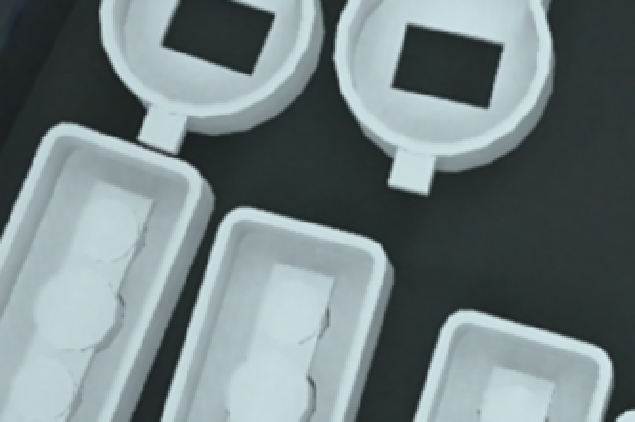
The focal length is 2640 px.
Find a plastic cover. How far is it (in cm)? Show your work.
Location: (249, 354)
Opposite edges: (193, 309), (370, 359)
Size in the image = sqrt((370 - 193)^2 + (359 - 309)^2) = 184 px
Physical size: about 1.8 cm
Depth = focal length * physical size / size in the image = 2640 * 1.8 / 184 = 25.8 cm
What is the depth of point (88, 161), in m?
0.271
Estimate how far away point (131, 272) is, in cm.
26.7
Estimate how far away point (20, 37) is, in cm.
26.8
